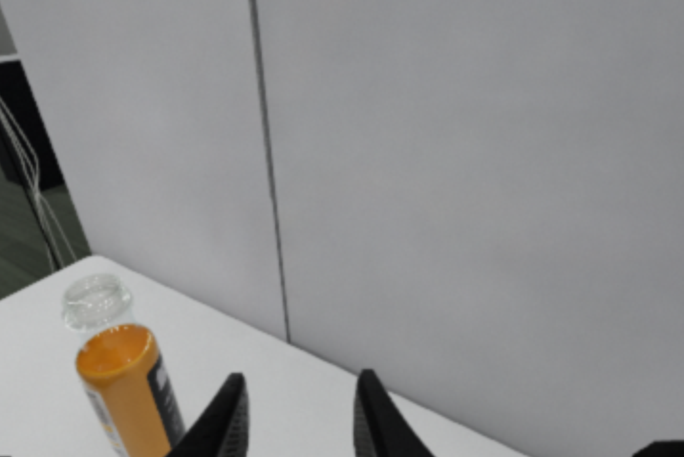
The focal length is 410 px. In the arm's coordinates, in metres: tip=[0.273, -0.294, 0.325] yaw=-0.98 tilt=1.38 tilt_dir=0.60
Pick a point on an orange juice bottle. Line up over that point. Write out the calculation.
Orange juice bottle: at (107, 324)
Where the gripper would land: below the image
Gap right in the image ≈ -0.125 m
Gap up in the image ≈ 0.103 m
Image right, in the arm's axes = (cos(yaw), sin(yaw)) = (cos(-0.98), sin(-0.98)) = (0.557, -0.830)
Image up, in the arm's axes = (-sin(yaw), cos(yaw)) = (0.830, 0.557)
Move = gap right × image right + gap up × image up = -0.125 × (0.557, -0.830) + 0.103 × (0.830, 0.557) = (0.016, 0.161) m
Goal = tip + move = (0.273, -0.294) + (0.016, 0.161) = (0.289, -0.133) m
Distance to move = √(0.016² + 0.161²) = 0.162 m
Lined up before moving (within 0.02 m)? 0.162 ≥ 0.02, so no
